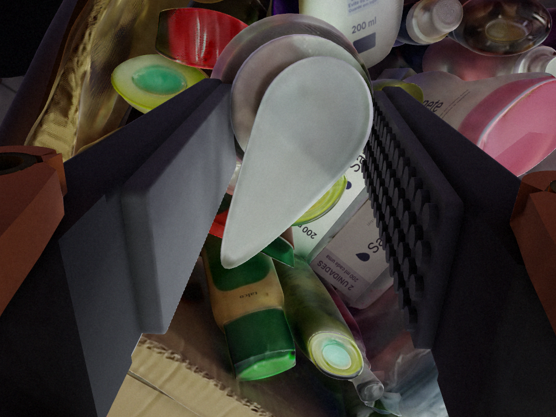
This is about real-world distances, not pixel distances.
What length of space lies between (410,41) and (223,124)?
0.26 meters

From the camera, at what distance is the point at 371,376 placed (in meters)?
0.33

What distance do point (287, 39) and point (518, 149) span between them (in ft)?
0.51

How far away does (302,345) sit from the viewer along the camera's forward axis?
30.2 cm

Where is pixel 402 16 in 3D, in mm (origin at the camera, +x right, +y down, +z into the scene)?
(83, -127, 306)

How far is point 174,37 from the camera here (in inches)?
8.95

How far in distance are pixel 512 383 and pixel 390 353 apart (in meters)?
0.33

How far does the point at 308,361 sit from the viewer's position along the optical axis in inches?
16.88

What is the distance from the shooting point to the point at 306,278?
0.36m

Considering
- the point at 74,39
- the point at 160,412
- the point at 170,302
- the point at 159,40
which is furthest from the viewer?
the point at 160,412

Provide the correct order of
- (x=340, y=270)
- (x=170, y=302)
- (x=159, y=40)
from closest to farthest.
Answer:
(x=170, y=302) → (x=159, y=40) → (x=340, y=270)

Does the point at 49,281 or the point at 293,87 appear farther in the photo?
the point at 293,87

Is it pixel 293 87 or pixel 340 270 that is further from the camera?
pixel 340 270

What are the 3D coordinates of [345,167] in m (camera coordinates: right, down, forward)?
(0.012, -0.007, 0.081)

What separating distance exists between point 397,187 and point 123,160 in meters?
0.04

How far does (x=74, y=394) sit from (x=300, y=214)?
0.161ft

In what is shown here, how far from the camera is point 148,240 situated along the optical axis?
0.05 meters

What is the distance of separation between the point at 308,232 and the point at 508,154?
217 mm

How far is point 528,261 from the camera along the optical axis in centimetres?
3.3

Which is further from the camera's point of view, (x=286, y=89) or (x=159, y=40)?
(x=159, y=40)

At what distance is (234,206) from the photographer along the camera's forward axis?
8.3 cm

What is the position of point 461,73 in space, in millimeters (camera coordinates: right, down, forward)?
(144, -106, 358)

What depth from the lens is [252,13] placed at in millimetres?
413
